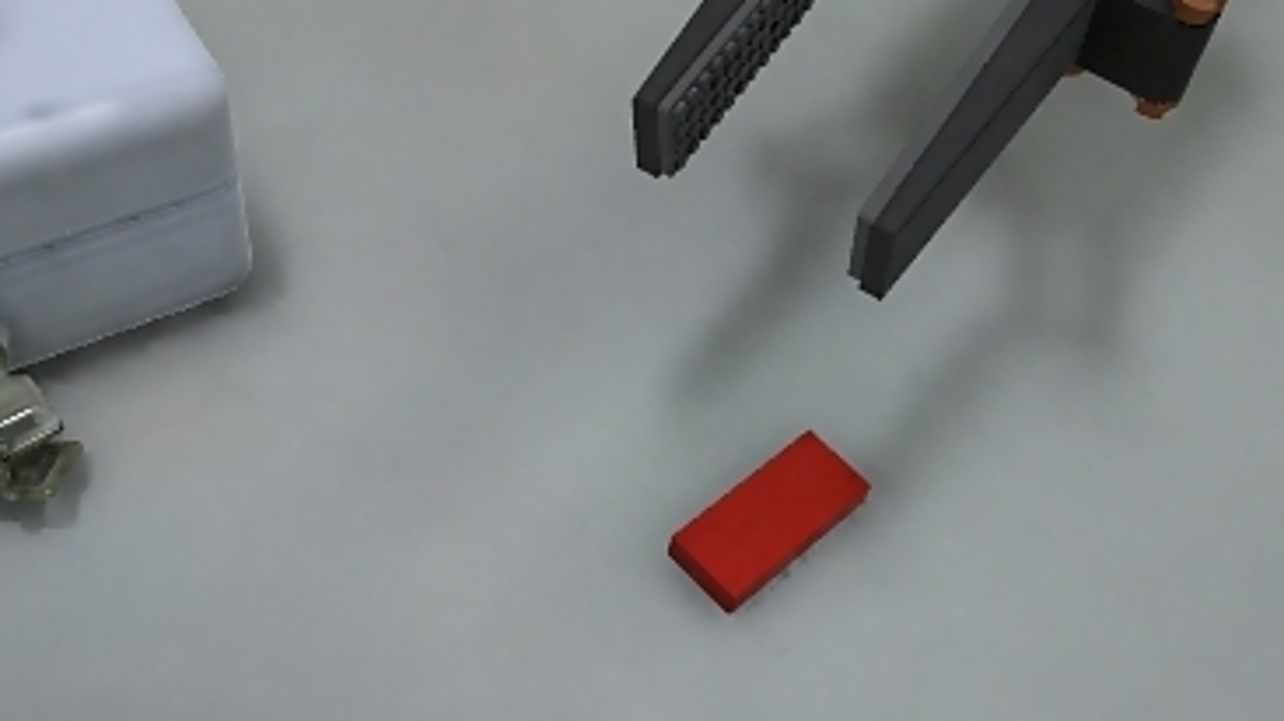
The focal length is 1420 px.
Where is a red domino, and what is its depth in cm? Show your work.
Location: (725, 547)
Endpoints: (739, 483), (800, 556)
Size in pixels = sqrt((800 - 739)^2 + (556 - 483)^2) = 95 px
Real size: about 2.0 cm
Depth = focal length * real size / size in pixels = 1420 * 2.0 / 95 = 29.9 cm
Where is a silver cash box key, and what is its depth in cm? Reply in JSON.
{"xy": [19, 463], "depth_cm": 27.3}
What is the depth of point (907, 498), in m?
0.314
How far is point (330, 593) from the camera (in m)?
0.275
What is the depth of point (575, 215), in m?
0.345
